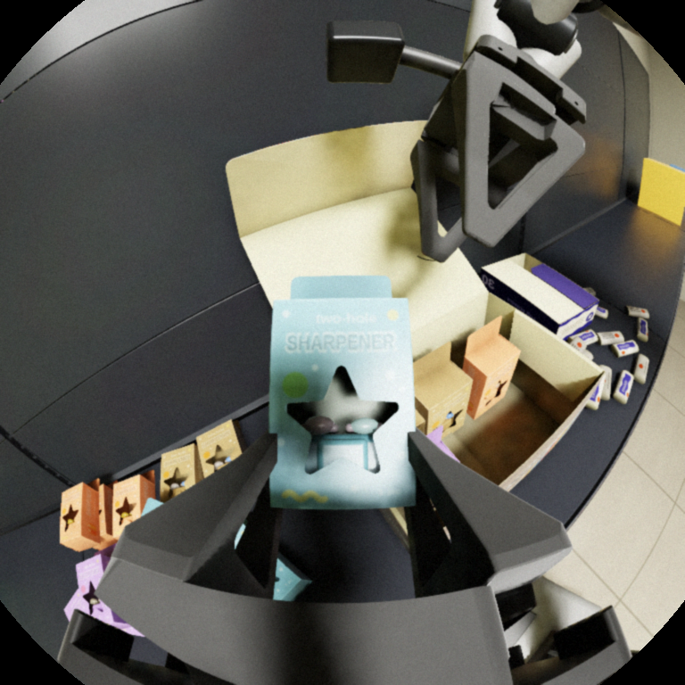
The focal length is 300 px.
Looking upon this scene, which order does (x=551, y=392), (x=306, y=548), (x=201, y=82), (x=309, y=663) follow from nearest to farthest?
(x=309, y=663)
(x=201, y=82)
(x=306, y=548)
(x=551, y=392)

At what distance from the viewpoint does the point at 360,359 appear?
0.102m

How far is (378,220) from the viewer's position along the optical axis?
291mm

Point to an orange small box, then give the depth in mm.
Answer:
[489, 371], 242 mm

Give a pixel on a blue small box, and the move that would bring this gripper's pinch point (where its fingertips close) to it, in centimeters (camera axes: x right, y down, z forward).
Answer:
(322, 355), offset (-0.7, -3.1, -1.1)

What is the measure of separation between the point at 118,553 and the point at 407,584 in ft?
0.801

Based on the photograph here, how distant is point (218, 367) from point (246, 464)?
276 millimetres

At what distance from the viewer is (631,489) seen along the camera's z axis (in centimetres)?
81.1

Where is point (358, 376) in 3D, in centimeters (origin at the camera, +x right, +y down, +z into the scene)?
(0.5, 1.2, 10.1)

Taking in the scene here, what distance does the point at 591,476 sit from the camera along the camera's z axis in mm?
201

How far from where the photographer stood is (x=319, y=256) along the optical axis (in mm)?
269

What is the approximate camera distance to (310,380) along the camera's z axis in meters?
0.101

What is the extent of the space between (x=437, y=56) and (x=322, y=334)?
178 millimetres

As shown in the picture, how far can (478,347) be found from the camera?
0.264m

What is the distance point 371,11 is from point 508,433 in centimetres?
47.6

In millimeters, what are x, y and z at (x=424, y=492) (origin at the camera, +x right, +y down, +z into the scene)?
(29, 53, 93)

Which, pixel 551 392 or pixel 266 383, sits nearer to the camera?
pixel 551 392

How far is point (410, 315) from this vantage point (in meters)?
0.269
